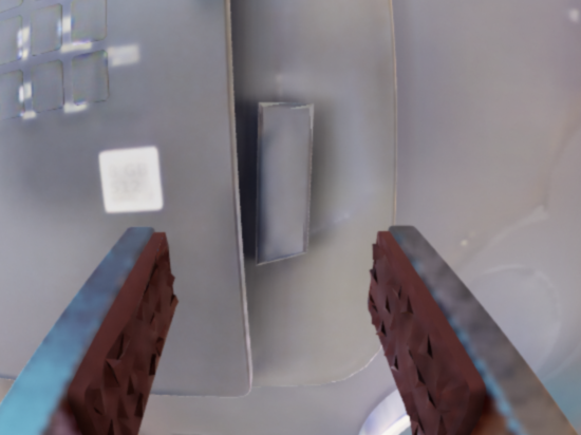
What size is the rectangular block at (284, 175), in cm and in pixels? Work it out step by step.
True size ≈ 4.9 cm
Edge pixels: (282, 259), (286, 102)
Apparent size = sqrt((286 - 282)^2 + (259 - 102)^2) = 157 px
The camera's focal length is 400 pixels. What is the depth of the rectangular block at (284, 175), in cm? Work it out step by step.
Distance from the camera = focal length * true size / apparent size = 400 * 4.9 / 157 = 12.5 cm
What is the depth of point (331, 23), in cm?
11.4
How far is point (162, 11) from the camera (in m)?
0.099
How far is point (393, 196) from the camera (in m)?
0.131
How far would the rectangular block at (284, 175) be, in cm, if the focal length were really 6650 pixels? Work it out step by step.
Distance from the camera = focal length * true size / apparent size = 6650 * 4.9 / 157 = 207.5 cm
